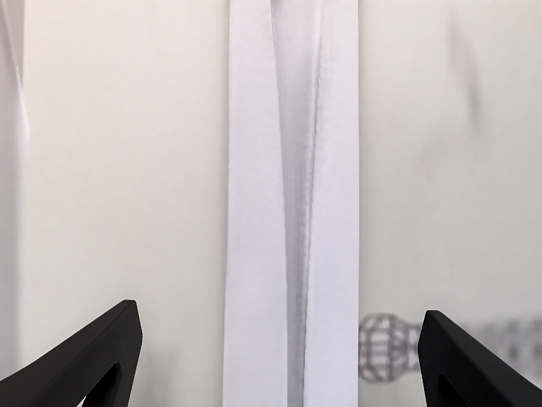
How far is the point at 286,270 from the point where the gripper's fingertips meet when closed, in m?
0.041

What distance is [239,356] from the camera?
14.9 cm

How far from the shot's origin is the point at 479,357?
8.3 centimetres

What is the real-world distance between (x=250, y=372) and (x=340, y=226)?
0.192 ft

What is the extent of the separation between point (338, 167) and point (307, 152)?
0.013 metres

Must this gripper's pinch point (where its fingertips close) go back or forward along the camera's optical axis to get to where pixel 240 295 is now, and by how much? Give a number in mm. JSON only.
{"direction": "forward", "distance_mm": 39}

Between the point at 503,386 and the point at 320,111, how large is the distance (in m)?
0.097

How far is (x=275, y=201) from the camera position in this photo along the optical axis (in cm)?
14.6

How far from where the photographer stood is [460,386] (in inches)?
3.38

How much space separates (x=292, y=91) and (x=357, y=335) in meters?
0.088

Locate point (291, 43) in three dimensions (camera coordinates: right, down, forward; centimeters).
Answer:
(0.7, -5.7, 15.5)

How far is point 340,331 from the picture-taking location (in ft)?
0.483

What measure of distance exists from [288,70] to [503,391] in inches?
4.66

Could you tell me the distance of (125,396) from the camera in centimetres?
10.3

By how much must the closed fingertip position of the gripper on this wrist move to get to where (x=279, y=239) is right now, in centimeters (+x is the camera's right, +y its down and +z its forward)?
(0.1, -1.9, 3.5)

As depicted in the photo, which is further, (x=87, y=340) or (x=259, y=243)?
(x=259, y=243)

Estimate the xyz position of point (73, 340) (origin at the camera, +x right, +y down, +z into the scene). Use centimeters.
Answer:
(-3.9, 2.7, 8.6)

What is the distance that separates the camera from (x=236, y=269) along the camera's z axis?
0.494 ft

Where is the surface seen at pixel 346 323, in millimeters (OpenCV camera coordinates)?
(26, 41, 148)

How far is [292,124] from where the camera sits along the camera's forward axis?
0.154 meters

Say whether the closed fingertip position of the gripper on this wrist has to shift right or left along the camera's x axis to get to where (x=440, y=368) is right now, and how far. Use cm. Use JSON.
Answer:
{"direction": "right", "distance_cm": 3.5}

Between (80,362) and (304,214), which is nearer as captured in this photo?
(80,362)

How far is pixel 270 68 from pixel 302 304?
0.081 metres

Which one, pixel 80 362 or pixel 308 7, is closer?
pixel 80 362

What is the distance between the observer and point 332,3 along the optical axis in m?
0.148
